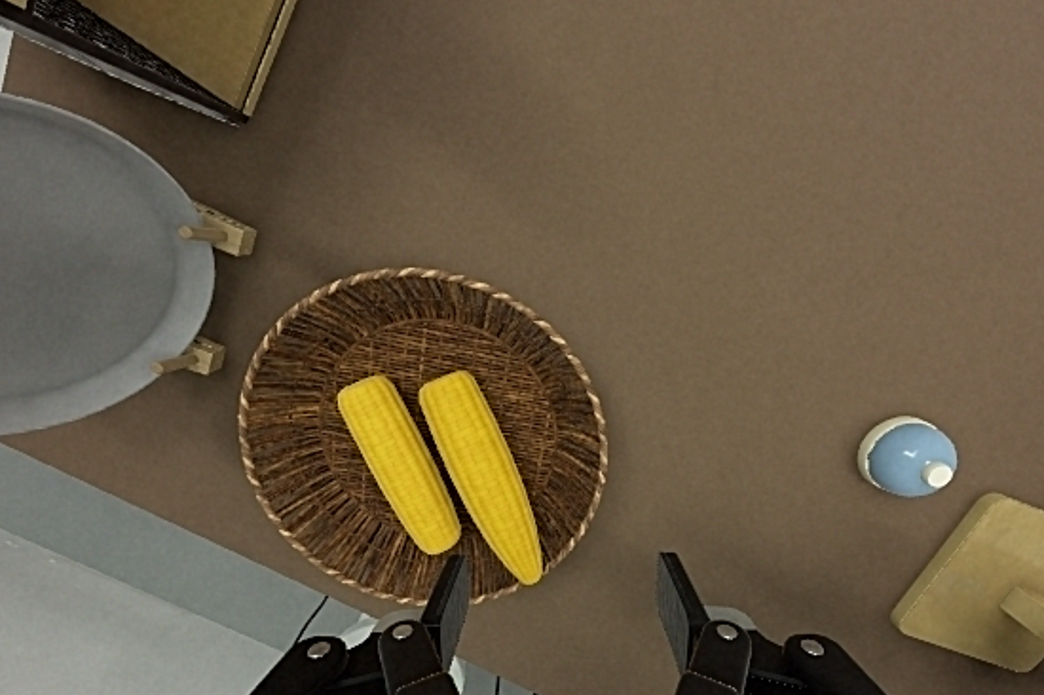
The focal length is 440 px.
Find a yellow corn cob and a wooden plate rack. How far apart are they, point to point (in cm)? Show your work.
Yellow corn cob: at (481, 450), depth ≈ 32.2 cm
Wooden plate rack: at (221, 226), depth ≈ 30.8 cm
Gap in the image plane ≈ 23.8 cm
Depth gap = 32.2 - 30.8 = 1.4 cm
Total distance = √(gap in the image plane² + depth gap²) = √(23.8² + 1.4²) = 23.8 cm
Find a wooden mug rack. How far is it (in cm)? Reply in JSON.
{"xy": [1022, 574], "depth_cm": 41.0}
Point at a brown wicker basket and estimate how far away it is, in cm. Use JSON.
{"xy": [502, 361], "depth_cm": 35.9}
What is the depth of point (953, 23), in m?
0.291
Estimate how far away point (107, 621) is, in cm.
123.5
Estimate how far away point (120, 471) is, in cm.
39.3
